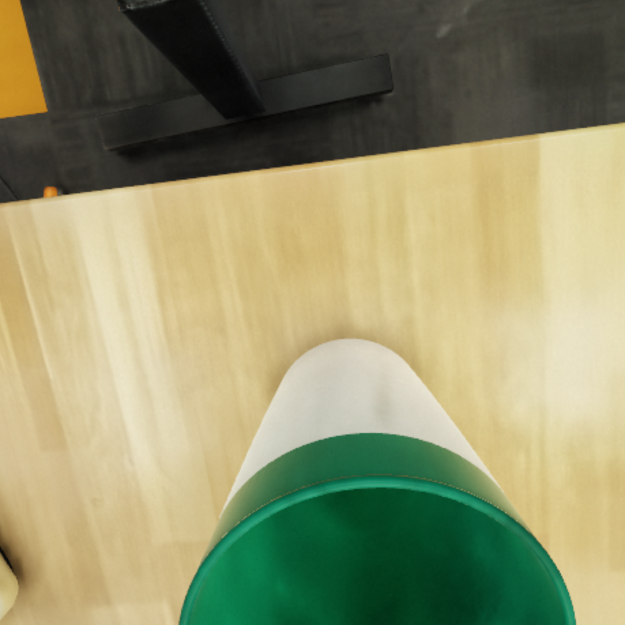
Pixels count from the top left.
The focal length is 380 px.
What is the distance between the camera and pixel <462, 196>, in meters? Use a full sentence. The estimated depth of pixel <462, 196> from the camera is 0.148 meters.
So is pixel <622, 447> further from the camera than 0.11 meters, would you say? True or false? True
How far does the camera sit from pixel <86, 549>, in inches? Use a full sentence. Seen from the camera, pixel <86, 549> lies at a depth of 7.6 inches.
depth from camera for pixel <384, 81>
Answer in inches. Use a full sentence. The depth of pixel <384, 81> is 29.1 inches.
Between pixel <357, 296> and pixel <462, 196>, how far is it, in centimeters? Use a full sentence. Measured point to point, pixel <462, 196> and pixel <357, 296> are 5.8 centimeters apart.
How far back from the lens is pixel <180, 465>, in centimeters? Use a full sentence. Seen from the camera, pixel <180, 465> lies at a depth of 18.1 centimeters.
